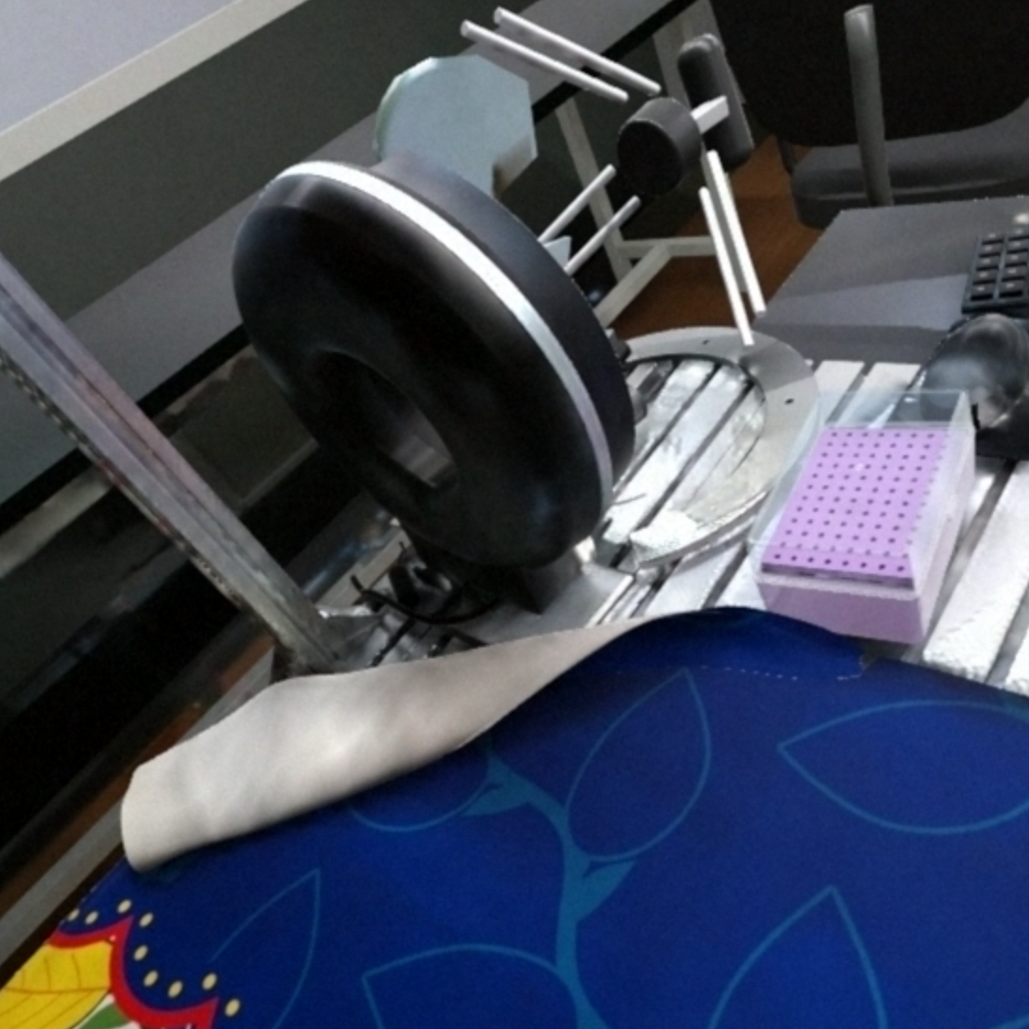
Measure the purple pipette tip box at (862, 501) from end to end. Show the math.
Real size ≈ 13.8 cm
Opposite edges: (823, 626), (899, 387)
Apparent size = √((899 - 823)² + (626 - 387)²) = 251 px
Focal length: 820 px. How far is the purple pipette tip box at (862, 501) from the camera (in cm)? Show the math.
Depth = focal length · real size / apparent size = 820 · 13.8 / 251 = 45.1 cm
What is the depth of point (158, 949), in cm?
45.0
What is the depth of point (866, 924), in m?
0.331
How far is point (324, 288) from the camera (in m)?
0.377
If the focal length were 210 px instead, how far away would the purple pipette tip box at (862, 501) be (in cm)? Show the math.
Depth = focal length · real size / apparent size = 210 · 13.8 / 251 = 11.5 cm
